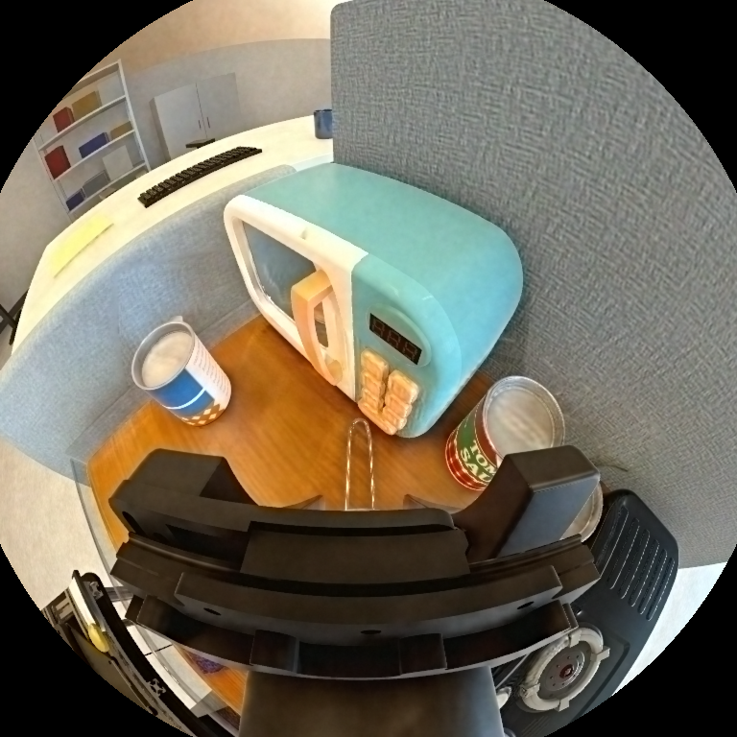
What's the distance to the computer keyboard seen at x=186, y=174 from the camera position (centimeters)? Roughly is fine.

about 51 cm

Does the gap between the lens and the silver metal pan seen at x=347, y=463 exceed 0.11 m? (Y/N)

Y

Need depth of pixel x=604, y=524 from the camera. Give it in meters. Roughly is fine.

about 0.15 m

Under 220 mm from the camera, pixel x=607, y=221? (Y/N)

Y

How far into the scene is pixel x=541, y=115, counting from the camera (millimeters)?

about 90 mm

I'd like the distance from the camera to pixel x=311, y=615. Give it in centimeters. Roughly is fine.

about 2 cm

